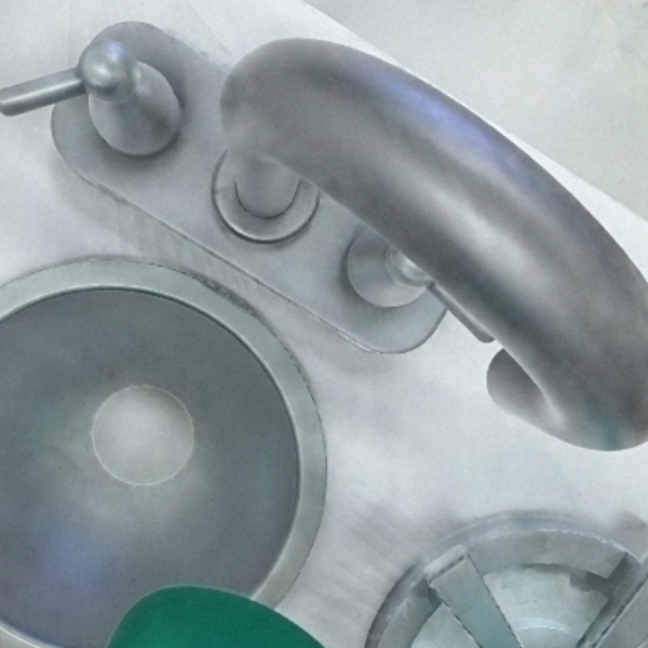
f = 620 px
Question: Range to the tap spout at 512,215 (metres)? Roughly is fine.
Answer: 0.07 metres

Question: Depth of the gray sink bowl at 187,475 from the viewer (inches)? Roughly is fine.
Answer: 12 inches

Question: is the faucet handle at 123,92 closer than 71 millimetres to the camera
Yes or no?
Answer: no

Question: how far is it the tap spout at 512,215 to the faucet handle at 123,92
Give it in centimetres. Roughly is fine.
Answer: 13 centimetres

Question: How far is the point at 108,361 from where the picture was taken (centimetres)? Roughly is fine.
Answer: 28 centimetres

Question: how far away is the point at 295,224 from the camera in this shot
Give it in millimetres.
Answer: 212 millimetres

